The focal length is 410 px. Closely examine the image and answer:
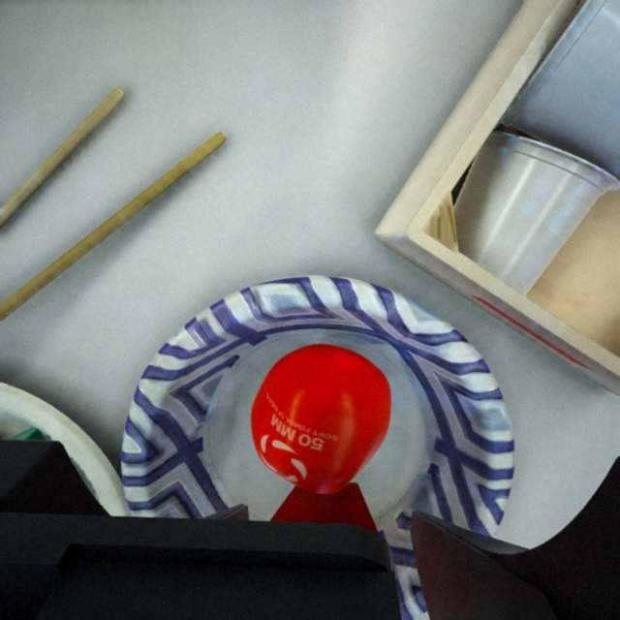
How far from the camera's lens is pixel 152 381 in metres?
0.150

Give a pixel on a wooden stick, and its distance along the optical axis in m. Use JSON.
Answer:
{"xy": [66, 261], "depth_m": 0.166}

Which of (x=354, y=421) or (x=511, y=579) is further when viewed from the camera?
(x=354, y=421)

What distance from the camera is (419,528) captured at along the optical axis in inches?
5.26

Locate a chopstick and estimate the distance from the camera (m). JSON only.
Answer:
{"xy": [70, 149], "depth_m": 0.168}

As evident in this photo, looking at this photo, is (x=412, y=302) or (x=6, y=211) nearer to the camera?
(x=412, y=302)

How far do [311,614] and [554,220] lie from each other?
13.7 cm

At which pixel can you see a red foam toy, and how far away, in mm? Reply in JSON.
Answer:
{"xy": [310, 422], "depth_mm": 145}

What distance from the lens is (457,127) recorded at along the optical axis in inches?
5.32

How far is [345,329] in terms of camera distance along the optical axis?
0.175 m

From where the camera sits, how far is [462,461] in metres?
0.170

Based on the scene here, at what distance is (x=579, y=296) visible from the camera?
178 millimetres

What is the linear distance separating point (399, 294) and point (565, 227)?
0.057 m

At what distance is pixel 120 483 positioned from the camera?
179 millimetres

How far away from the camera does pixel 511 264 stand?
0.455 feet

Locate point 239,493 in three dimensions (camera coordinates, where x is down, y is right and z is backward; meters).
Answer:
(0.086, -0.033, -0.195)

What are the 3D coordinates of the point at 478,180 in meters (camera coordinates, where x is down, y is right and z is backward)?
(-0.044, 0.057, -0.141)

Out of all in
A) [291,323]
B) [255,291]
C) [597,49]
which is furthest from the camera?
[291,323]

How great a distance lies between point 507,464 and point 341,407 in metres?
0.069

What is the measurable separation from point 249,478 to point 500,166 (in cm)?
16.8
